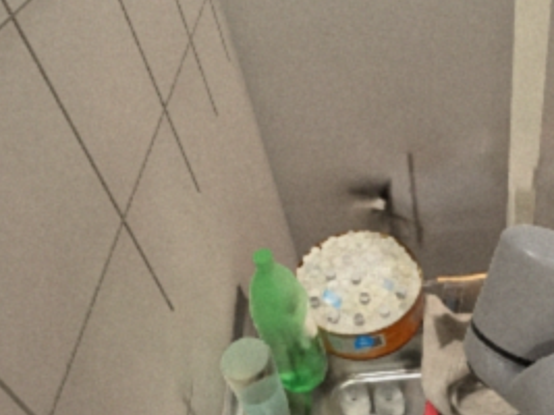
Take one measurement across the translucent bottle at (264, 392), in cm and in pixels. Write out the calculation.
Real span ≈ 6.2 cm
Edge pixels: (241, 404), (281, 384)
Span in the image = √((281 - 241)² + (404 - 384)²) = 45 px
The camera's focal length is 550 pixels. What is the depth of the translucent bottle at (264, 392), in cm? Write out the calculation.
Distance = focal length × real span / span in the image = 550 × 6.2 / 45 = 75.8 cm
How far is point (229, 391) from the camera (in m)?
0.912
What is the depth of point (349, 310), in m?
0.938
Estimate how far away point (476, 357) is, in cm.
37.0
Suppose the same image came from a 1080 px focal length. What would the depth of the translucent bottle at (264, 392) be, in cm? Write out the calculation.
Distance = focal length × real span / span in the image = 1080 × 6.2 / 45 = 148.8 cm
